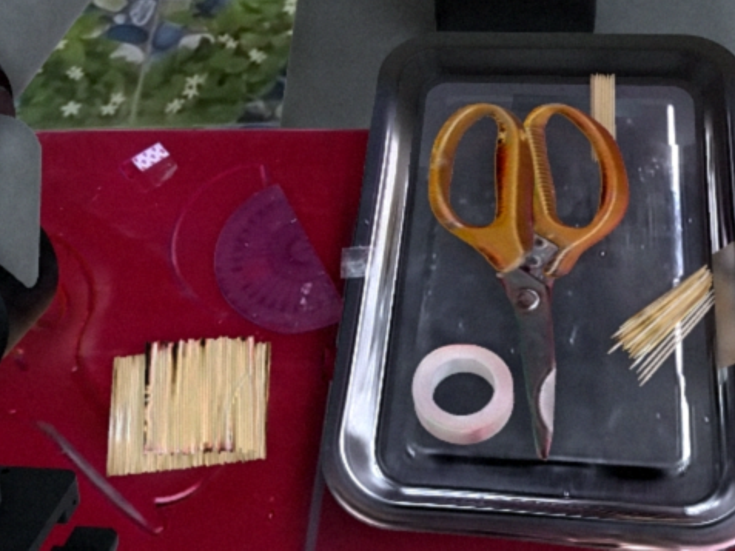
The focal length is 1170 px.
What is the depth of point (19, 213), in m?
0.399
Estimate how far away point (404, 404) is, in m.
0.591
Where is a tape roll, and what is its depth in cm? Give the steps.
Location: (443, 360)
Opposite edges: (463, 343), (463, 444)
Span in the image = 444 - 343 = 101 px
Physical span ≈ 5.0 cm
Distance = focal length · physical span / span in the image = 1170 · 5.0 / 101 = 57.9 cm
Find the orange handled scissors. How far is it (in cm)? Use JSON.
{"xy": [536, 202], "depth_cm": 64.3}
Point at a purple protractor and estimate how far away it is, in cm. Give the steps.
Location: (296, 287)
Opposite edges: (224, 297), (314, 248)
Span in the image = √((314 - 224)² + (297 - 248)²) = 102 px
Physical span ≈ 5.6 cm
Distance = focal length · physical span / span in the image = 1170 · 5.6 / 102 = 64.2 cm
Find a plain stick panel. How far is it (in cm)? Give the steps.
Location: (222, 405)
Opposite edges: (144, 397), (255, 394)
Span in the image = √((255 - 144)² + (397 - 394)²) = 111 px
Physical span ≈ 5.8 cm
Distance = focal length · physical span / span in the image = 1170 · 5.8 / 111 = 61.1 cm
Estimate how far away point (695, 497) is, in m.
0.549
